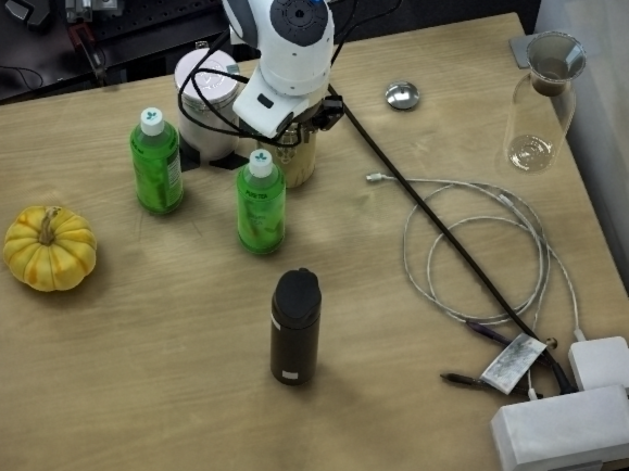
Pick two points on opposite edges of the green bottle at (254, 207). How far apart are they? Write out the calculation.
Real span ≈ 6.4 cm
Opposite edges: (237, 207), (284, 207)
Apparent span = 284 − 237 = 47 px
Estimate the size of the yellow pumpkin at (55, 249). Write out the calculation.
Real span ≈ 12.8 cm
Opposite edges: (3, 249), (96, 249)
Apparent span = 96 − 3 = 93 px
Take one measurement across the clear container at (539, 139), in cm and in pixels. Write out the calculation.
Real span ≈ 8.9 cm
Opposite edges: (512, 94), (573, 114)
Apparent span = √((573 − 512)² + (114 − 94)²) = 64 px
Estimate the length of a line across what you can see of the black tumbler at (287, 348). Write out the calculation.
Real span ≈ 6.2 cm
Opposite edges: (270, 348), (317, 350)
Apparent span = √((317 − 270)² + (350 − 348)²) = 47 px
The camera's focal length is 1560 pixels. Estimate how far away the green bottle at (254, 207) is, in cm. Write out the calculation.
Distance from the camera = focal length × real span / apparent span = 1560 × 6.4 / 47 = 212.4 cm
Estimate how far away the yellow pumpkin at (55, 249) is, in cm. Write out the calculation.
Distance from the camera = focal length × real span / apparent span = 1560 × 12.8 / 93 = 214.7 cm
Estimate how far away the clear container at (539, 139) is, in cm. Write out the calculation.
Distance from the camera = focal length × real span / apparent span = 1560 × 8.9 / 64 = 216.9 cm
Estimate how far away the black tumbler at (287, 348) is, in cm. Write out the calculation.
Distance from the camera = focal length × real span / apparent span = 1560 × 6.2 / 47 = 205.8 cm
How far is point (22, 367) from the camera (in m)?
2.133
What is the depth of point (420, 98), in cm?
236.7
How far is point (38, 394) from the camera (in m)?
2.113
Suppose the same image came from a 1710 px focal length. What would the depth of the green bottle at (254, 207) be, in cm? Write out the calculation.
Distance from the camera = focal length × real span / apparent span = 1710 × 6.4 / 47 = 232.9 cm
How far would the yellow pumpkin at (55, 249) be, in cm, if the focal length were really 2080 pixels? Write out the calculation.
Distance from the camera = focal length × real span / apparent span = 2080 × 12.8 / 93 = 286.3 cm
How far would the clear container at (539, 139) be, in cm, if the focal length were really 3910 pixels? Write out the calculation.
Distance from the camera = focal length × real span / apparent span = 3910 × 8.9 / 64 = 543.7 cm
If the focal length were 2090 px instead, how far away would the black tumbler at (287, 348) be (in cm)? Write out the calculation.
Distance from the camera = focal length × real span / apparent span = 2090 × 6.2 / 47 = 275.7 cm
